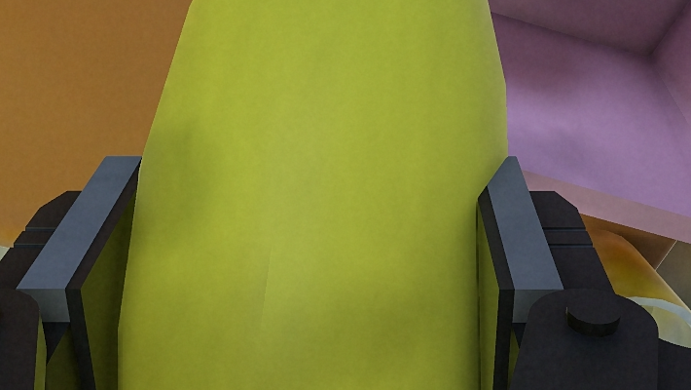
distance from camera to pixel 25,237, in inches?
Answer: The depth is 4.5 inches.
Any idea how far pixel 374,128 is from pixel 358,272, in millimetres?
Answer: approx 17 millimetres
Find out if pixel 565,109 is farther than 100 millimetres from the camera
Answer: yes
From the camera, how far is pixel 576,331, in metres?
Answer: 0.085 metres or so.
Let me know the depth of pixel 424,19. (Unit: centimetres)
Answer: Depth: 11.6 centimetres.
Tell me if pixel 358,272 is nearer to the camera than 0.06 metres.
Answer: no
